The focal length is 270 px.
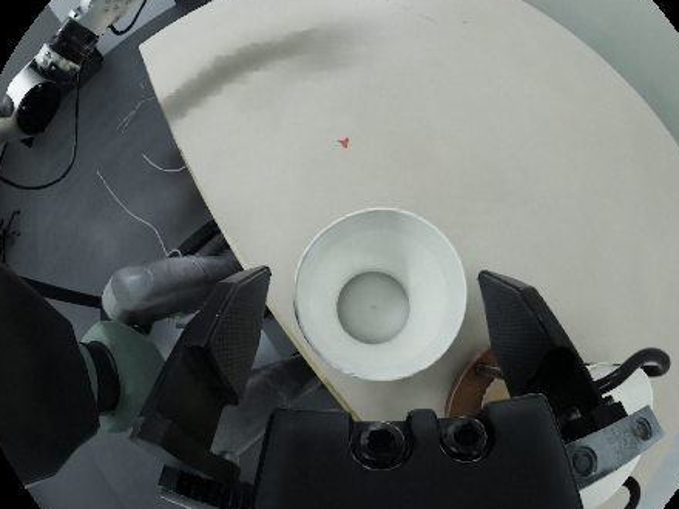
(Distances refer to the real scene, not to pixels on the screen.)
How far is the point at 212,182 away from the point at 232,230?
0.057 m

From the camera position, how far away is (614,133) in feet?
0.724

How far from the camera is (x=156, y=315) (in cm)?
34.8

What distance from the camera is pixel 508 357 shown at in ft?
0.238

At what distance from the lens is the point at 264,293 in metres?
0.099

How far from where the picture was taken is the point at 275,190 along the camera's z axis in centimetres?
22.1

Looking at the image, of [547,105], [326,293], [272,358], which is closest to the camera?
[326,293]

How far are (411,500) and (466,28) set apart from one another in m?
0.491

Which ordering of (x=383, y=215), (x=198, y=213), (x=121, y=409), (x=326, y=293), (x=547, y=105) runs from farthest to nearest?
(x=198, y=213), (x=547, y=105), (x=121, y=409), (x=326, y=293), (x=383, y=215)

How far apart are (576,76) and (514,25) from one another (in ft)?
0.480

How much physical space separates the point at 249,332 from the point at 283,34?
402 millimetres

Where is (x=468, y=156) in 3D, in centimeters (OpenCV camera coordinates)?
(11.5, -8.9, 21.7)

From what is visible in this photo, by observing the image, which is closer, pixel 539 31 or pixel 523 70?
pixel 523 70

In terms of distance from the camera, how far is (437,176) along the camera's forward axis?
0.213 m

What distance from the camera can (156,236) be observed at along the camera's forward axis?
1106 millimetres

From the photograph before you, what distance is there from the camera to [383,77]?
0.252 meters

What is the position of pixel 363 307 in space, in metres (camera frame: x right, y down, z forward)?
(0.016, 0.036, 0.182)

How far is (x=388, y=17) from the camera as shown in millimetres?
296

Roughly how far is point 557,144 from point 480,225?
162mm

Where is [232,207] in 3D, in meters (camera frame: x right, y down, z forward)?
(-0.092, -0.040, 0.220)

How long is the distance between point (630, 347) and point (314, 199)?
13.67 inches

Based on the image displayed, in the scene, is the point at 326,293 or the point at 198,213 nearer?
the point at 326,293

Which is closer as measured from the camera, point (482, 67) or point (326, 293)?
point (326, 293)
